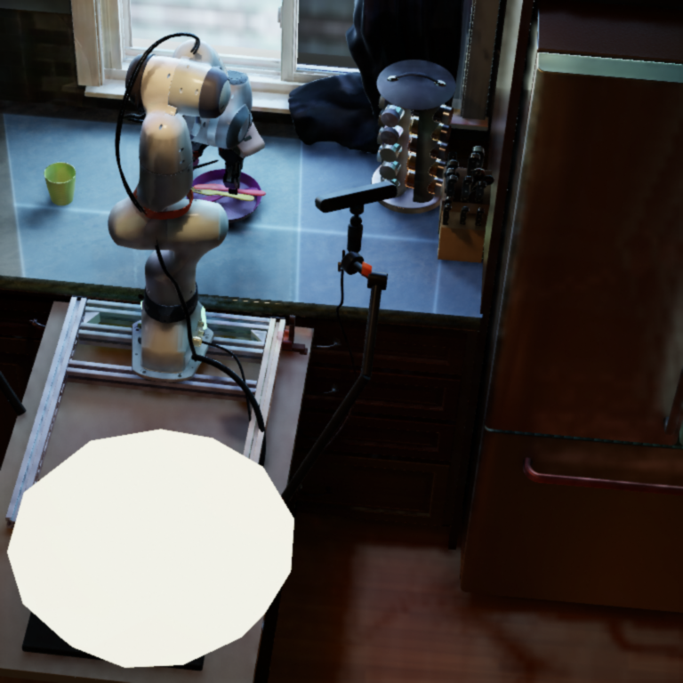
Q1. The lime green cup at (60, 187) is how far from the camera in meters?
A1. ~4.4 m.

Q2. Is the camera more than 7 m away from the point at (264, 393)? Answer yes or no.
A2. No.

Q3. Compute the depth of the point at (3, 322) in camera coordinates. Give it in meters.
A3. ~4.4 m.

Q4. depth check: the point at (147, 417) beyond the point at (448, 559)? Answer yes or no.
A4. No.

